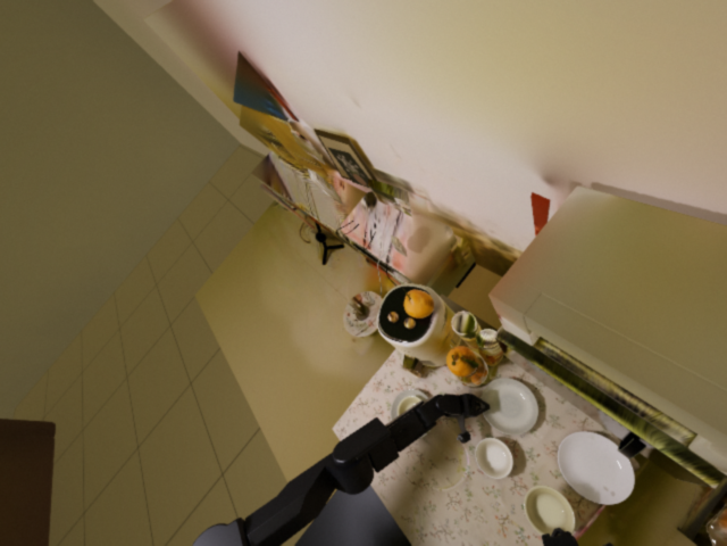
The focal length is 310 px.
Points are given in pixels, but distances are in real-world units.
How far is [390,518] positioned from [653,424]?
89.5 cm

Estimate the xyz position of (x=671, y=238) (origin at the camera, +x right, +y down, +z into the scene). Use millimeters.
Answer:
(524, -59, 524)

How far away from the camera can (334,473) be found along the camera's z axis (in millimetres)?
836

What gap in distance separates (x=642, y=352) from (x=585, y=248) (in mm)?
199

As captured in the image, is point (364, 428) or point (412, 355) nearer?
point (364, 428)

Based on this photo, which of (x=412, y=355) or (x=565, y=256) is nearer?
(x=565, y=256)

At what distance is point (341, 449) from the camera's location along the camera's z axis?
0.855 m

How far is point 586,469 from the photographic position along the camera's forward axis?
85.8 centimetres

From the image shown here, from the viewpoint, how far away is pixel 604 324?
515mm

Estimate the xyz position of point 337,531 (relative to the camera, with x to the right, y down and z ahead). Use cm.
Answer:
(-9.6, 96.9, 115.6)

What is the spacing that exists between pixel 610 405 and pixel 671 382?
233 millimetres

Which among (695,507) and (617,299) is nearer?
(617,299)

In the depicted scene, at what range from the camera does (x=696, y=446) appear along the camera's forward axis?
1.695 feet

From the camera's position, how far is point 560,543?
690 millimetres

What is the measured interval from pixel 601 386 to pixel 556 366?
88 mm

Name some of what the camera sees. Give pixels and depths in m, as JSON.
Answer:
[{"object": "cream bowl", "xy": [550, 507], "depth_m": 0.811}, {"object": "microwave", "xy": [687, 462], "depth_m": 0.554}, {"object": "white bowl", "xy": [491, 458], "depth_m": 0.973}, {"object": "white plate", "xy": [583, 452], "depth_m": 0.876}, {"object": "speckled plate", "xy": [515, 403], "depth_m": 1.007}]

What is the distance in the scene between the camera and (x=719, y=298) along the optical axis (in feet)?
1.513

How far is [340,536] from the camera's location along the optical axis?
45.11 inches
